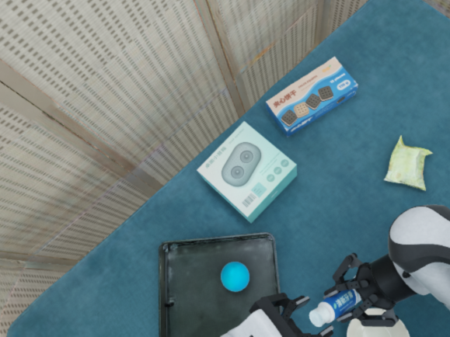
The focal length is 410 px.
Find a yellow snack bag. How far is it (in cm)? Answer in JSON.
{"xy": [409, 165], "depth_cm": 92.8}
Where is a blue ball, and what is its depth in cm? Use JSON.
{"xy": [236, 273], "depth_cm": 90.6}
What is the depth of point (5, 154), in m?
1.01
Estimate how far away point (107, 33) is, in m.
0.94
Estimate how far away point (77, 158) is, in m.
1.21
